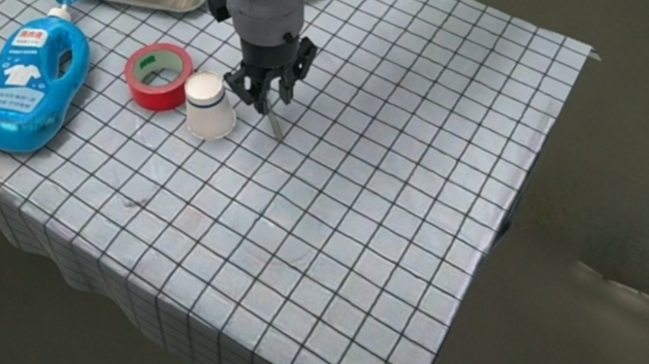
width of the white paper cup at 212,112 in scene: 63 mm
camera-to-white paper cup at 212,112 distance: 875 mm
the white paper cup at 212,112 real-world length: 101 mm
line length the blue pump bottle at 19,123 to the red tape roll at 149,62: 208 mm
